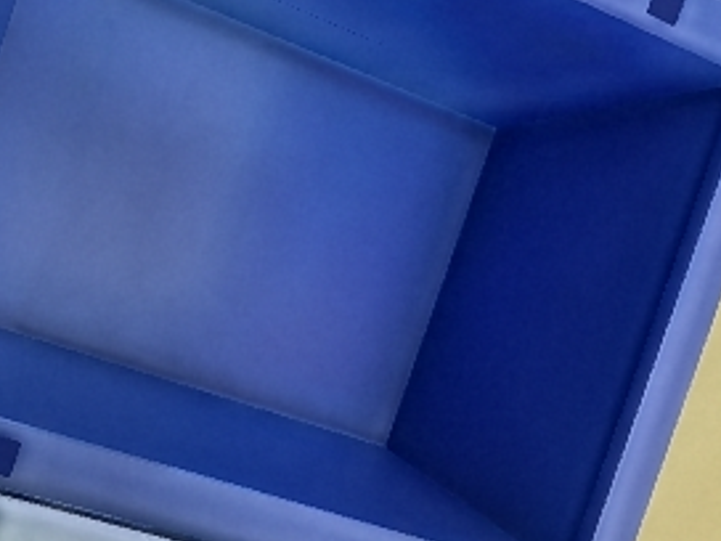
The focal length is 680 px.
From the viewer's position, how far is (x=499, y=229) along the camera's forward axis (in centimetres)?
20.3

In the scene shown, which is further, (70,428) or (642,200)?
(642,200)

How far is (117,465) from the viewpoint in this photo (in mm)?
107

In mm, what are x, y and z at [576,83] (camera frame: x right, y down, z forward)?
(45, -43, 174)

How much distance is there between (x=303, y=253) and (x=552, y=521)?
0.289ft

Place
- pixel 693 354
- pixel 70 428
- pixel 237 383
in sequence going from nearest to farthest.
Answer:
pixel 70 428
pixel 693 354
pixel 237 383

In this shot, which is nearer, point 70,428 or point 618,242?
point 70,428

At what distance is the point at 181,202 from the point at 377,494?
0.292 feet

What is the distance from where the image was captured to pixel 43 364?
5.62 inches

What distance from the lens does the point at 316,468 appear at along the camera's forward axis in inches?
6.00

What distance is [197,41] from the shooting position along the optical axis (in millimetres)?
179

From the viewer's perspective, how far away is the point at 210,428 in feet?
0.49

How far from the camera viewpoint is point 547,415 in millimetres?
167

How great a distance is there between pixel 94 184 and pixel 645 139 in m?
0.13

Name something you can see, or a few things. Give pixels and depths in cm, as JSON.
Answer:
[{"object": "blue bin", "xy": [306, 234], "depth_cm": 19.7}]

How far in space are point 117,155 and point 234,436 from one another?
8.1 cm

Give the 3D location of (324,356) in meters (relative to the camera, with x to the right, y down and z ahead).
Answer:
(-0.013, 0.025, 0.203)

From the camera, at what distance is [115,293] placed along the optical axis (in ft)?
0.57
